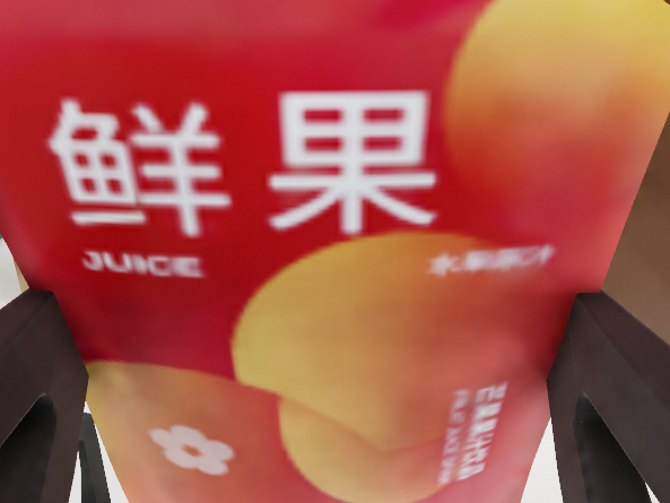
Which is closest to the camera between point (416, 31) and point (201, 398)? point (416, 31)
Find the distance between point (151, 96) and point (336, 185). 19 mm
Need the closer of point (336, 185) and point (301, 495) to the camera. point (336, 185)
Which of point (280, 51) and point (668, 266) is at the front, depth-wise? point (280, 51)
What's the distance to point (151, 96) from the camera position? 70 mm
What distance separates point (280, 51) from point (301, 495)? 71 mm
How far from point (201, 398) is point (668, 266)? 113 mm
